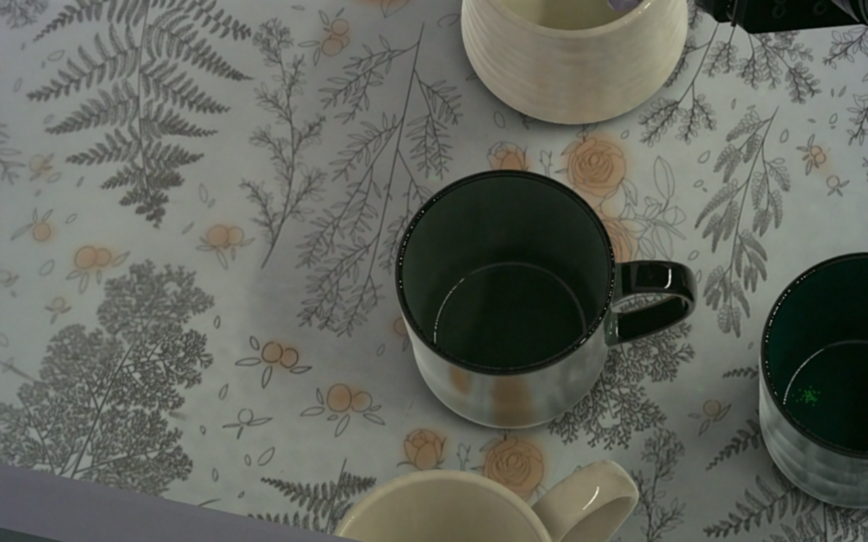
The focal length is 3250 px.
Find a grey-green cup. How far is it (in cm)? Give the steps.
Location: (517, 337)
Edge pixels: (448, 184), (598, 377)
Apparent size = √((598 − 448)² + (377 − 184)²) = 244 px
Actual size ≈ 10.8 cm
Depth = focal length × actual size / apparent size = 3250 × 10.8 / 244 = 143.9 cm
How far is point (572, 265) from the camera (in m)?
1.416
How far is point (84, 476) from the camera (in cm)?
141.5
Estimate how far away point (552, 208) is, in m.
1.377
